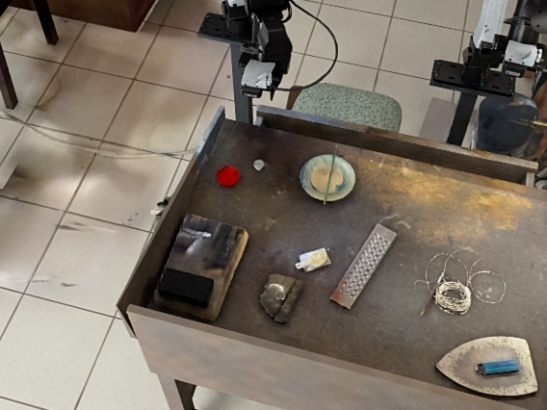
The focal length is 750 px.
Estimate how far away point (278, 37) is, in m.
1.423
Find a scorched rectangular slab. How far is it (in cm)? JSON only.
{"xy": [202, 266], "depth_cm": 152.4}
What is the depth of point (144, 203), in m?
2.577
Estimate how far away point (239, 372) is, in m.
1.479
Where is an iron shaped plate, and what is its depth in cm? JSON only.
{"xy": [497, 350], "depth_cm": 145.5}
